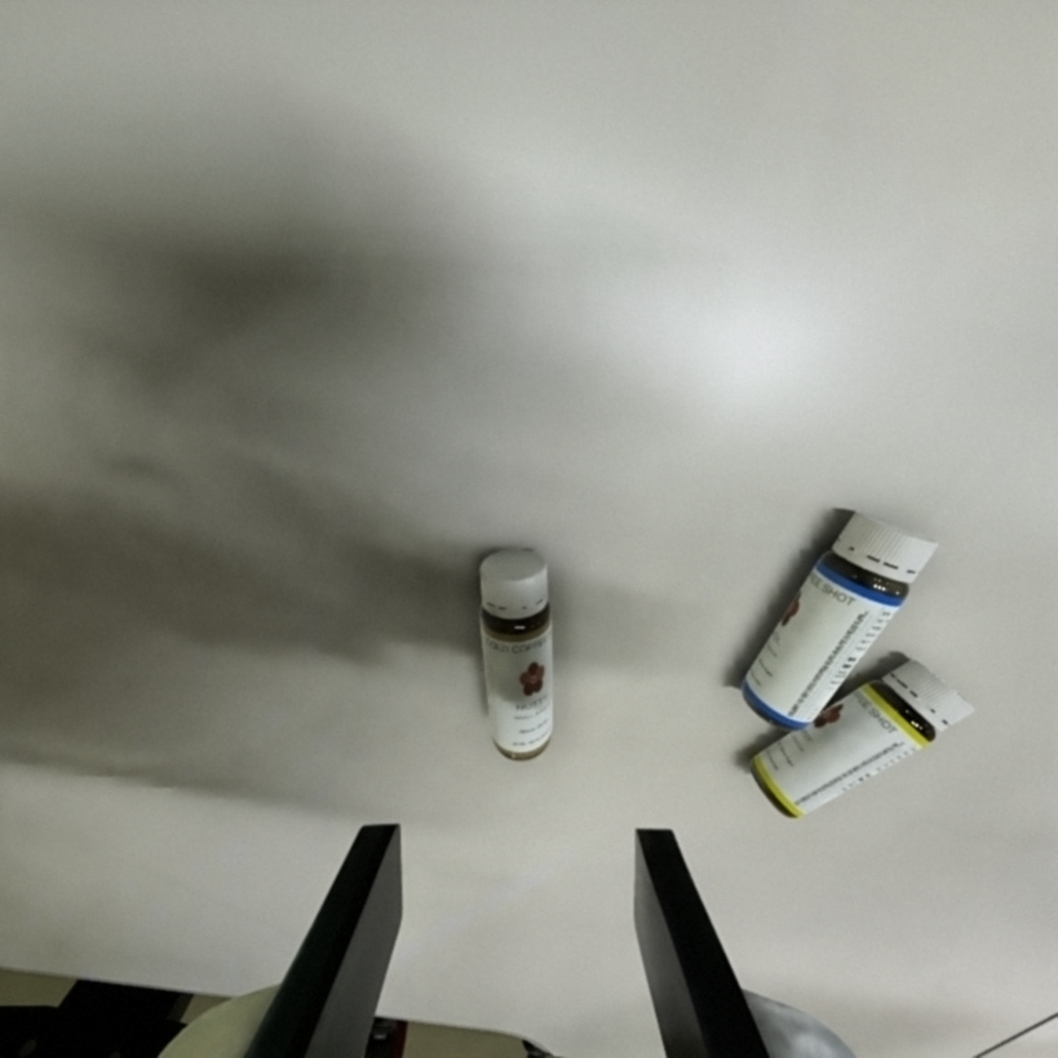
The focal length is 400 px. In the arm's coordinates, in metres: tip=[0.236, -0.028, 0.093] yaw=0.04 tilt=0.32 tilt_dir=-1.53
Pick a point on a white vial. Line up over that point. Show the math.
White vial: pixel (521, 661)
Going straight down, the gripper lands at: (521, 673)
Gap right in the image ≈ 0.000 m
Gap up in the image ≈ 0.004 m
Image right, in the arm's axes = (cos(yaw), sin(yaw)) = (cos(0.04), sin(0.04)) = (0.999, 0.040)
Image up, in the arm's axes = (-sin(yaw), cos(yaw)) = (-0.040, 0.999)
Move = gap right × image right + gap up × image up = 0.000 × (0.999, 0.040) + 0.004 × (-0.040, 0.999) = (0.000, 0.004) m
Goal = tip + move = (0.236, -0.028) + (0.000, 0.004) = (0.236, -0.024) m
Distance to move = √(0.000² + 0.004²) = 0.004 m
Lined up already (within 0.02 m)? 0.004 < 0.02, so yes
